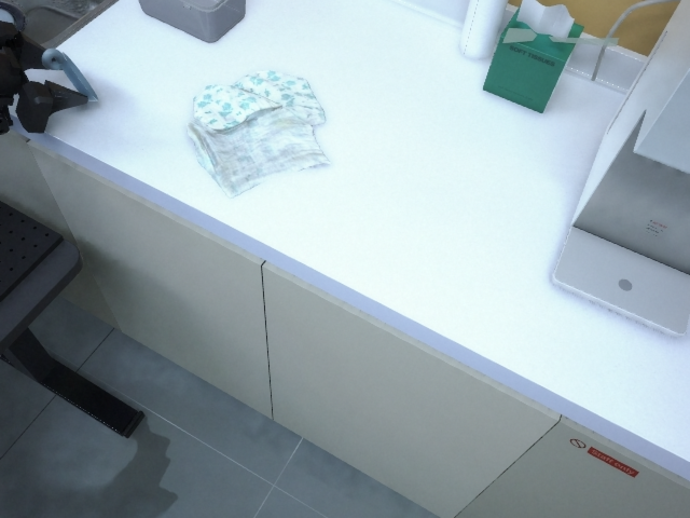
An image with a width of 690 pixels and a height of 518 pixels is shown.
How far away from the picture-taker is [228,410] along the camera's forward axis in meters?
1.598

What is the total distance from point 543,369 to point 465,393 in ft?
0.525

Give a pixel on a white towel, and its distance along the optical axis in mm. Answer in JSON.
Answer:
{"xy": [242, 157], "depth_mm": 932}

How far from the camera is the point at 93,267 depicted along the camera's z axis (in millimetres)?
1343

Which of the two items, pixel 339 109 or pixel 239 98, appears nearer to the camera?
pixel 239 98

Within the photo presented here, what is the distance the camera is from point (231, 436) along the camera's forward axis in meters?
1.562

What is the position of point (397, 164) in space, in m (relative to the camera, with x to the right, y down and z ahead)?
(0.080, -0.145, 0.955)

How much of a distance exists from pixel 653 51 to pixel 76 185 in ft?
3.029

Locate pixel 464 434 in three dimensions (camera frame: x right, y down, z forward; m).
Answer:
(0.196, 0.288, 1.022)

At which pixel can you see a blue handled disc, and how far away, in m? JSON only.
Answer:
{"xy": [74, 78], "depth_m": 0.906}

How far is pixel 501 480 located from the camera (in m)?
1.087

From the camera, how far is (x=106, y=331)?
1.693 m

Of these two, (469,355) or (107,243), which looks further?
(107,243)

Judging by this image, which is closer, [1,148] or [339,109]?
[339,109]

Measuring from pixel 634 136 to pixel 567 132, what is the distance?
297 mm

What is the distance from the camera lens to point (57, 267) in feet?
3.191

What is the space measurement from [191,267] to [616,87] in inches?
31.64

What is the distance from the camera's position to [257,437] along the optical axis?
5.136ft

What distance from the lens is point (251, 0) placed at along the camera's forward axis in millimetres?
1152
